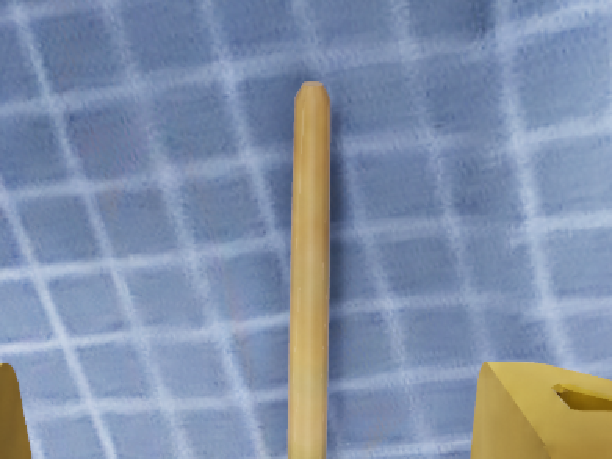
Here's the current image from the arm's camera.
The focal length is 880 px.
Question: Work out which of the wooden chopstick at pixel (312, 119) and pixel (487, 440) is closer to the camera.
Answer: pixel (487, 440)

Question: hey which is further back, pixel (329, 196) or pixel (503, 433)
Answer: pixel (329, 196)

Question: 20 centimetres — is pixel (493, 431) closer than that to the camera?
Answer: yes

Question: What's the range from the camera to pixel (302, 361)? Use cm. Leave out the unit.
Answer: 13.5

Question: I want to know how far pixel (578, 375) is from the camera. Use cm. Leave out the unit.
Answer: 7.0

Question: How far does the camera sit from pixel (476, 436)? Use cm. Leave out the unit.
Answer: 7.8

Question: If I drew a straight line from the wooden chopstick at pixel (312, 119) to pixel (329, 196), how long would it be? Use cm. Leave out the unit.
Answer: 1.2

